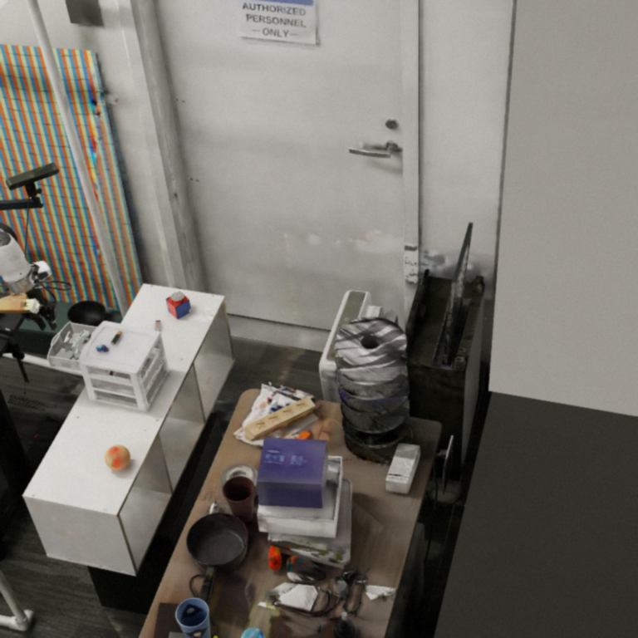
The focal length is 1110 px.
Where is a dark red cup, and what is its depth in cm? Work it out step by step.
Location: (238, 489)
Edges: (225, 498), (253, 500)
Size in pixels = √((253 − 225)² + (500 − 498)²) = 28 px
Physical size ≈ 7.8 cm
Distance = focal length × physical size / size in pixels = 1110 × 7.8 / 28 = 309.2 cm
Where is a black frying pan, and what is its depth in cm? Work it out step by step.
Location: (222, 554)
Edges: (188, 532), (231, 568)
Size in pixels = √((231 − 188)² + (568 − 532)²) = 56 px
Physical size ≈ 16.1 cm
Distance = focal length × physical size / size in pixels = 1110 × 16.1 / 56 = 319.1 cm
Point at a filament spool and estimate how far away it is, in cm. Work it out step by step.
Location: (373, 359)
Edges: (335, 350), (406, 350)
Size in pixels = 406 − 335 = 71 px
Physical size ≈ 19.3 cm
Distance = focal length × physical size / size in pixels = 1110 × 19.3 / 71 = 301.7 cm
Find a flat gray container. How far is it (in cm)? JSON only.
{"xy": [321, 547], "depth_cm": 301.7}
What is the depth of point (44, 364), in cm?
469.2
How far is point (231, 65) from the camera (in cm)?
387.8
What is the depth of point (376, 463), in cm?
328.6
